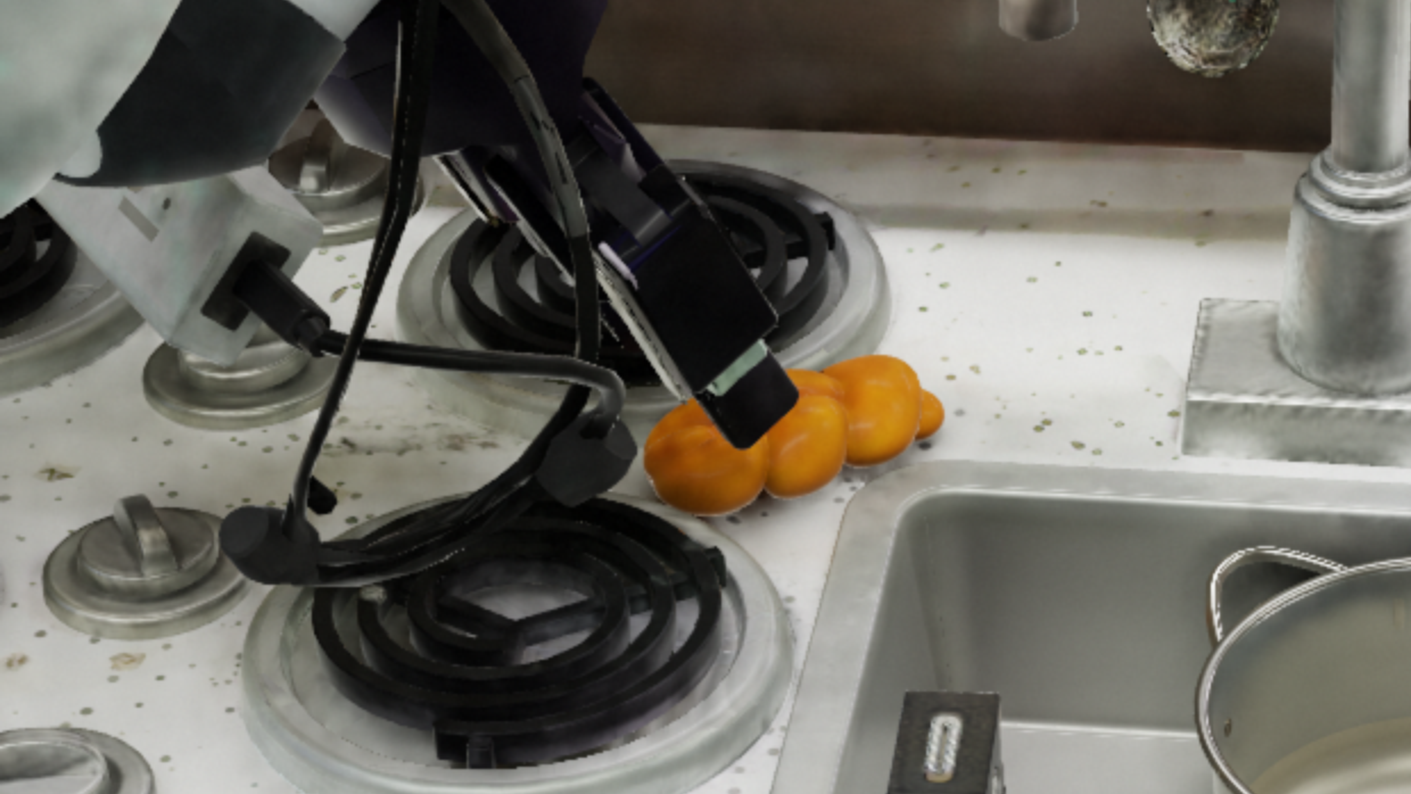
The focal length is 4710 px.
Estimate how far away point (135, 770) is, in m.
1.121
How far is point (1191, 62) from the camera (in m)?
1.268
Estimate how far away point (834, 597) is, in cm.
117.4
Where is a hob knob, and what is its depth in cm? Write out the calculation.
Position in the image: (121, 553)
Edge pixels: (77, 544), (216, 544)
Span in the image = 216 - 77 = 139 px
True span ≈ 3.5 cm
Depth = focal length * true span / span in the image = 4710 * 3.5 / 139 = 118.6 cm
